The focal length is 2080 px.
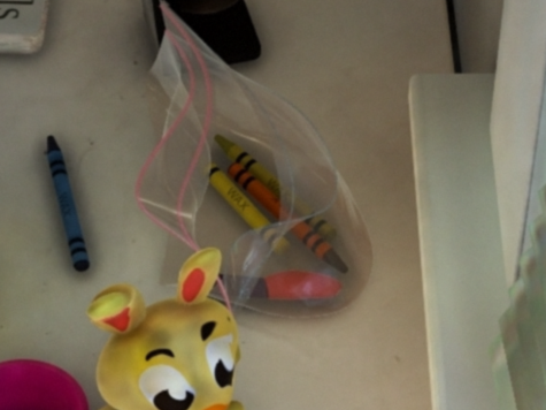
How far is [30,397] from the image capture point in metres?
0.91

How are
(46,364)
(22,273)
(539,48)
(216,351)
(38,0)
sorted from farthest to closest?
(38,0) > (22,273) > (46,364) > (216,351) > (539,48)

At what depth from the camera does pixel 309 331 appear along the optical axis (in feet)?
3.12

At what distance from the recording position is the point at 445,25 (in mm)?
1086

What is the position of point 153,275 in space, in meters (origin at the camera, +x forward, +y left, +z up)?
(0.971, 0.056, -0.033)

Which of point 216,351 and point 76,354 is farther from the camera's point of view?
point 76,354

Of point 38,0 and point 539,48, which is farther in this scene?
point 38,0

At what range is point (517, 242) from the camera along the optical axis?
83.7 centimetres

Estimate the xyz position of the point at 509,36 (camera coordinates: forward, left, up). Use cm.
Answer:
(85.8, -9.8, 7.0)

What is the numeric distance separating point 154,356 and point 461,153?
0.19 meters

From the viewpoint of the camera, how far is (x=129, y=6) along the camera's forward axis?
1.09 m

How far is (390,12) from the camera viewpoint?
1.09 m

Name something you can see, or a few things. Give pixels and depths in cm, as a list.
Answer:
- blue crayon [63,191]: 99.5 cm
- yellow crayon [253,219]: 98.6 cm
- yellow bunny toy [150,397]: 83.0 cm
- olive-yellow crayon [254,168]: 100.7 cm

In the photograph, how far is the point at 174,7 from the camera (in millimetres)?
1037

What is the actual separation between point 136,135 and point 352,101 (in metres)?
0.11

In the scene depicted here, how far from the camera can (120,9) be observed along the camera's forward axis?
1091mm

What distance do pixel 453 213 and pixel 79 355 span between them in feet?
0.60

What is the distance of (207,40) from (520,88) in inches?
10.96
